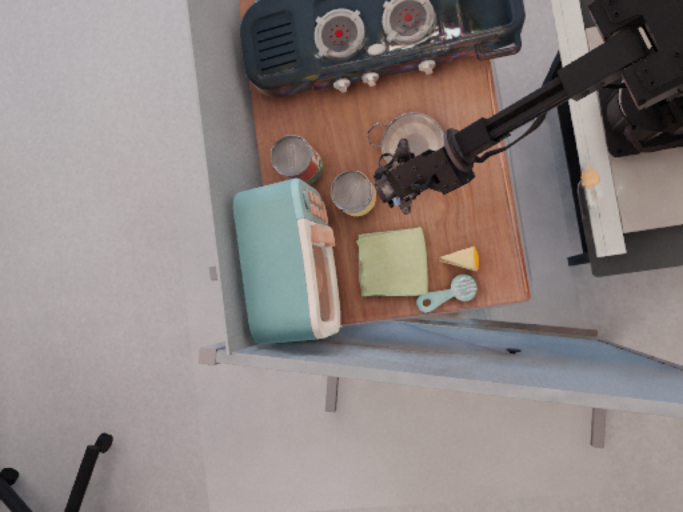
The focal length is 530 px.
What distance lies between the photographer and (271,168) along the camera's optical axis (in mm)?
910

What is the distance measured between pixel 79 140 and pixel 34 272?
465 millimetres

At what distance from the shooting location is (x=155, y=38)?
5.694ft

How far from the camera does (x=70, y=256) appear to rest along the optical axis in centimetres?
175.0

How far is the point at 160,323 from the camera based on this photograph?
65.86 inches

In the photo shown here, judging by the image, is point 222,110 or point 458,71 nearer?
point 222,110

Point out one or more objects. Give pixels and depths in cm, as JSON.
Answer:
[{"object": "yellow cheese wedge", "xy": [468, 255], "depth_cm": 80.0}, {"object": "teal toy microwave", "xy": [284, 298], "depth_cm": 73.4}, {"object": "green towel", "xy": [390, 258], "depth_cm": 85.3}, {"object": "tomato sauce can", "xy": [294, 156], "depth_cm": 82.5}, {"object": "teal brush", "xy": [466, 290], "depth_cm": 80.9}]

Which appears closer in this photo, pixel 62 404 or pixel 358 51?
pixel 358 51

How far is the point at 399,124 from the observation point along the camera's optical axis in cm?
85.4

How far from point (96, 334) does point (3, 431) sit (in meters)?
0.469

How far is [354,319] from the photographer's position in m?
0.866

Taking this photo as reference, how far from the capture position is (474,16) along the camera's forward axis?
84.3cm

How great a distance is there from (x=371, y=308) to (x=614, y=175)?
0.420 m

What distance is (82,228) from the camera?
5.734 ft

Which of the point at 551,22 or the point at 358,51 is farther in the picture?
the point at 551,22

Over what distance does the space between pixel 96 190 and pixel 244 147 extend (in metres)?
1.082

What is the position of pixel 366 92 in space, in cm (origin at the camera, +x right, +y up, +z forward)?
(4.1, 27.2, 88.5)

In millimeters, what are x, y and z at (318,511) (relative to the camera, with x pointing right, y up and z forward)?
(-68, -740, 1541)
